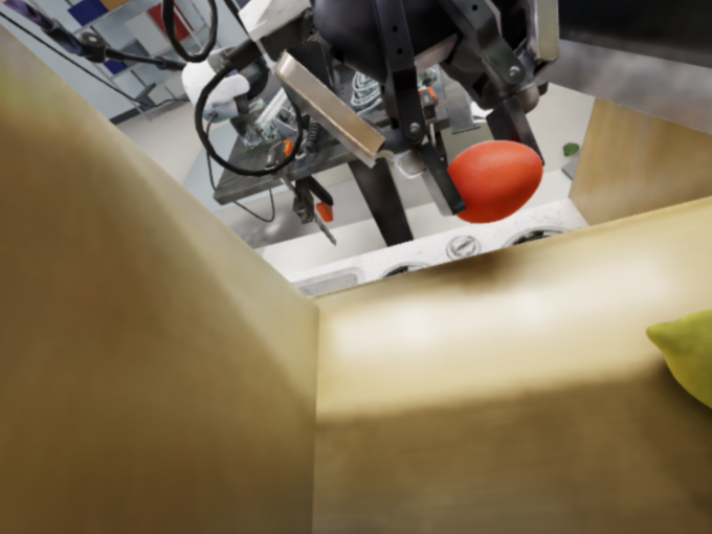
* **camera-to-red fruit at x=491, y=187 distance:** 12.4 centimetres
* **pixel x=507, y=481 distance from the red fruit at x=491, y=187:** 12.2 centimetres
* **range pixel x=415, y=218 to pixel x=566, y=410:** 120.2 centimetres
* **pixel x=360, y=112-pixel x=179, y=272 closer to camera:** pixel x=179, y=272
